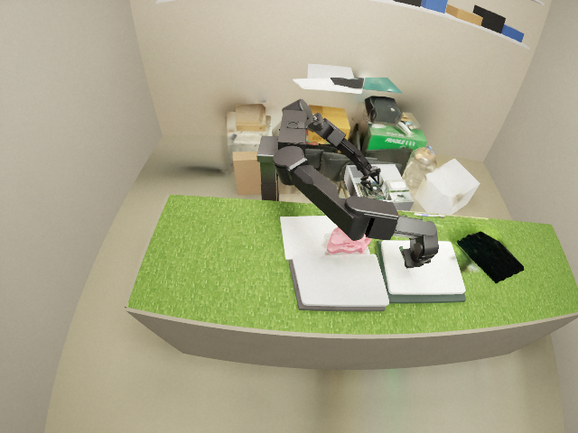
distance from camera to the brown carton near column 247, row 115: 240.8 cm
depth to the white box near column 439, row 191: 209.2 cm
distance from camera to the flat rectangular slab near column 408, row 299: 100.0 cm
range to the black cloth near column 480, row 246: 114.6 cm
greater camera distance (the surface at column 314, row 175, the water jar near column 420, row 159): The water jar near column 420, row 159
